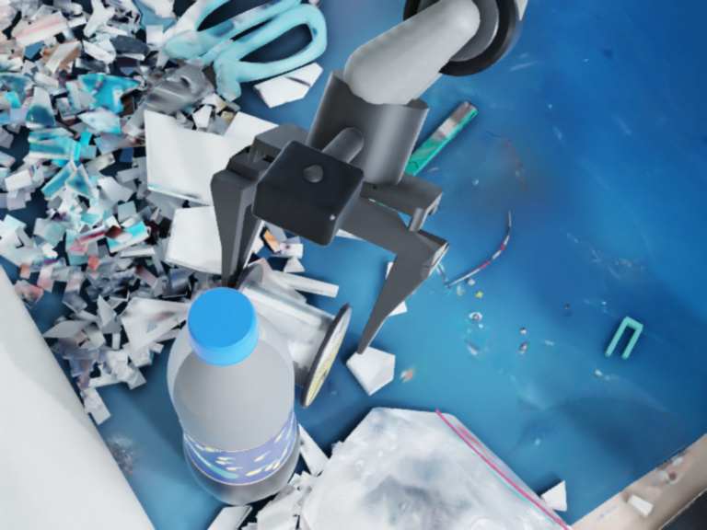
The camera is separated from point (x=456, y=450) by 64 centimetres.
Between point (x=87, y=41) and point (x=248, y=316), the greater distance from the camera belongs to point (x=87, y=41).
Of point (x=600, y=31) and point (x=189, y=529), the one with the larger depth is point (x=600, y=31).
